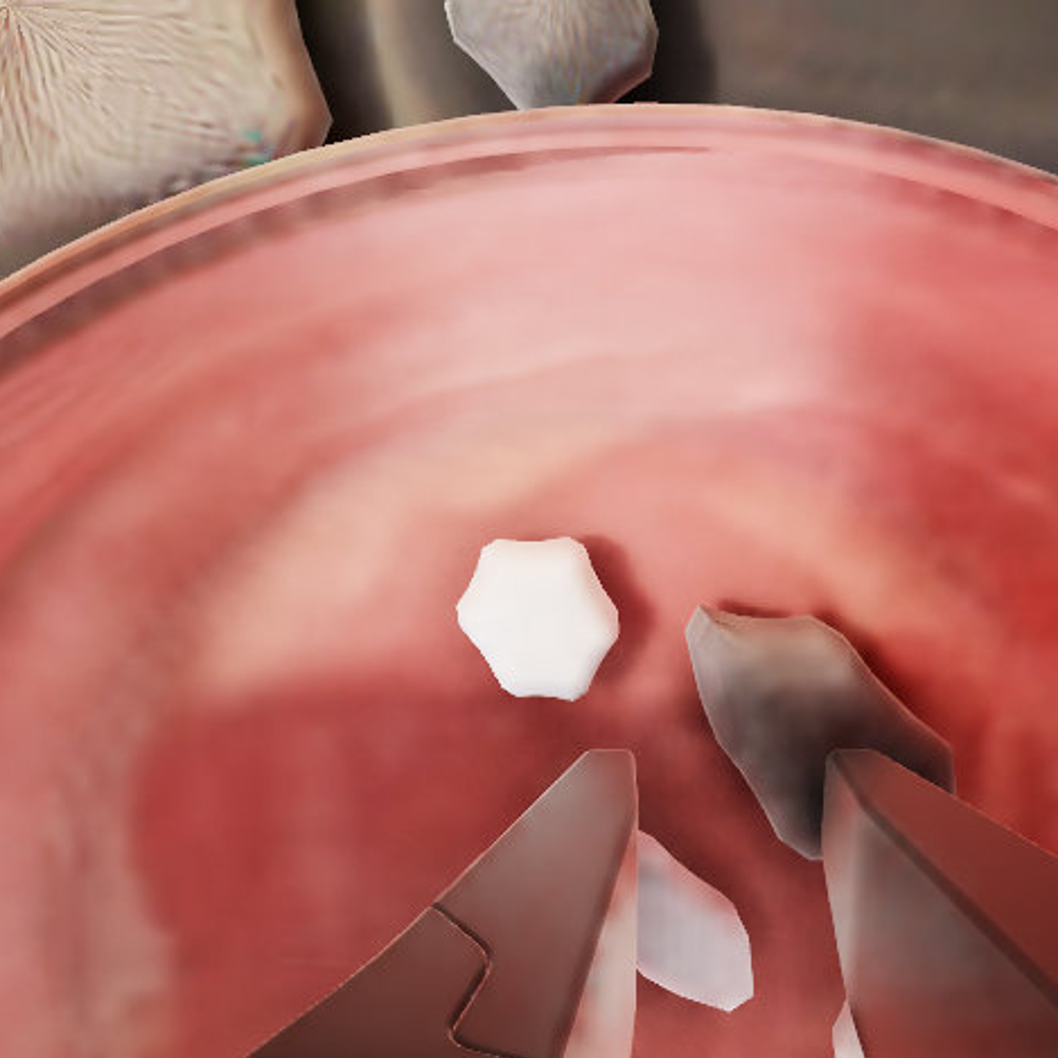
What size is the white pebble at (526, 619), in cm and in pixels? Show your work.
Real size: about 1.4 cm
Opposite edges: (457, 619), (618, 619)
Size in pixels = 618 - 457 = 161 px
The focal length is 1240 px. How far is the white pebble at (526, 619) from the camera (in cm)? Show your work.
Depth = focal length * real size / size in pixels = 1240 * 1.4 / 161 = 10.8 cm
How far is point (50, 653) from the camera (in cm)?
10.3
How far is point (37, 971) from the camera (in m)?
0.114
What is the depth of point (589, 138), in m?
0.068
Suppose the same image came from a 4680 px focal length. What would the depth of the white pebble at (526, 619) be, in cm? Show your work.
Depth = focal length * real size / size in pixels = 4680 * 1.4 / 161 = 40.7 cm
